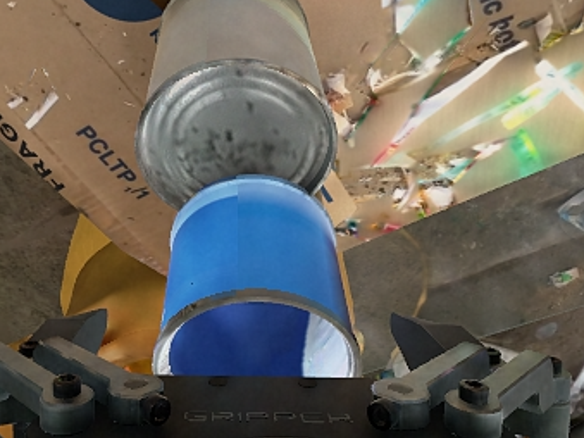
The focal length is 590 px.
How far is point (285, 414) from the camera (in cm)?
11.9
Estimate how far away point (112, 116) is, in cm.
45.8
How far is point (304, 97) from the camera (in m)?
0.210
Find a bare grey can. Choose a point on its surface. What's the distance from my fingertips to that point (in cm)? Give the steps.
Where the fingertips would meet: pixel (247, 307), depth ~ 22.9 cm
Bare grey can: pixel (273, 97), depth ~ 21.0 cm
Ahead = object depth - fingertip depth = 21.0 - 22.9 = -1.9 cm
Right of the fingertips ~ 0.8 cm
Down from the fingertips ~ -7.9 cm
Straight-line distance = sqrt(ahead**2 + right**2 + down**2) = sqrt((-1.9)**2 + 0.8**2 + (-7.9)**2) = 8.2 cm
